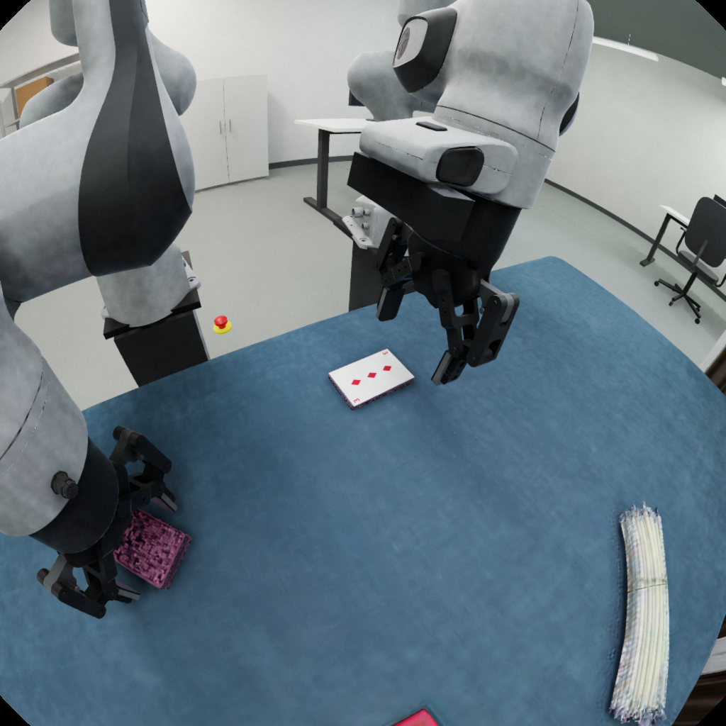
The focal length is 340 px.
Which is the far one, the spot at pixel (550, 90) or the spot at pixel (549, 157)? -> Of the spot at pixel (550, 90) and the spot at pixel (549, 157), the one farther from the camera is the spot at pixel (549, 157).
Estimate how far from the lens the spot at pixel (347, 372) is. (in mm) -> The z-distance from the camera to the spot at pixel (347, 372) is 410 mm.
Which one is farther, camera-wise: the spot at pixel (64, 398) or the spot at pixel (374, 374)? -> Depth comparison of the spot at pixel (64, 398) and the spot at pixel (374, 374): the farther is the spot at pixel (374, 374).
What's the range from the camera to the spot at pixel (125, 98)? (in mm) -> Seen from the camera, the spot at pixel (125, 98) lies at a depth of 85 mm.
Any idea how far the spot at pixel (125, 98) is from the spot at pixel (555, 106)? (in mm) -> Straight-line distance, the spot at pixel (125, 98) to the spot at pixel (555, 106): 226 mm.
